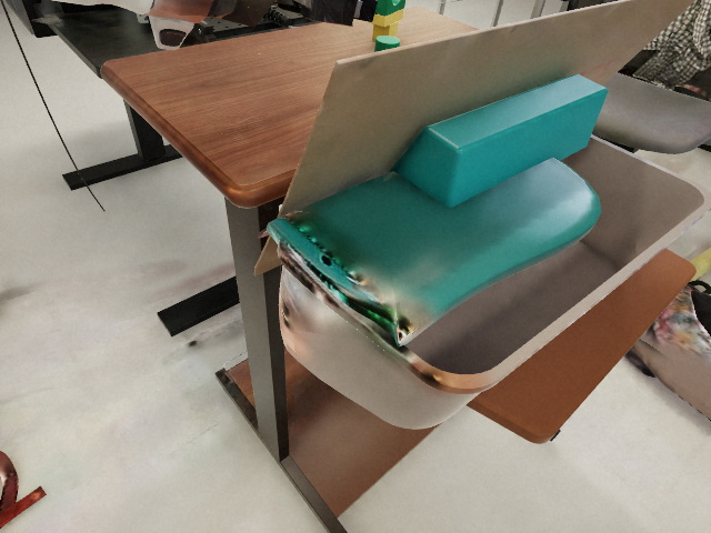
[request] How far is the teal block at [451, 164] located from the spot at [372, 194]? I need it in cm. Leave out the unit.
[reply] 7.7
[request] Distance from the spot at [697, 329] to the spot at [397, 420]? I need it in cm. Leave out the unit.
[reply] 121.3
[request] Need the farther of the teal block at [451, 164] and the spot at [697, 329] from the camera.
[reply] spot at [697, 329]
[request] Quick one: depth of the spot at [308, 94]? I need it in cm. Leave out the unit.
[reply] 56.1
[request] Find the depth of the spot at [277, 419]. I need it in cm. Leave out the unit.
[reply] 79.7
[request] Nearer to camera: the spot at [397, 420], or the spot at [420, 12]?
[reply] spot at [397, 420]
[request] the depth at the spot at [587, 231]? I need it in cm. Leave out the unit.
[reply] 42.6
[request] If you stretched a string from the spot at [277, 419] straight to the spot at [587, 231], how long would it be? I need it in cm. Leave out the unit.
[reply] 59.4
